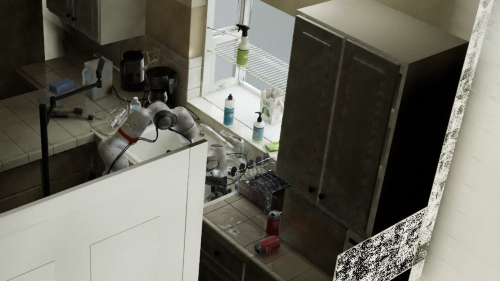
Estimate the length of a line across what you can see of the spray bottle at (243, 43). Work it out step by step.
True size ≈ 25.0 cm
Edges: (243, 25), (243, 66)
Size in pixels = 66 - 25 = 41 px
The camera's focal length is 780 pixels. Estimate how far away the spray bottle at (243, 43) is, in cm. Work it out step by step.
Distance from the camera = focal length * true size / size in pixels = 780 * 25.0 / 41 = 475.6 cm
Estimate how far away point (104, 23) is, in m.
4.77
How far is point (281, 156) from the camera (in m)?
3.65
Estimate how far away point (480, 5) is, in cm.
314.3
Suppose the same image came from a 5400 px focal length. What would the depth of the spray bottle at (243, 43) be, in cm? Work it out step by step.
Distance from the camera = focal length * true size / size in pixels = 5400 * 25.0 / 41 = 3292.7 cm
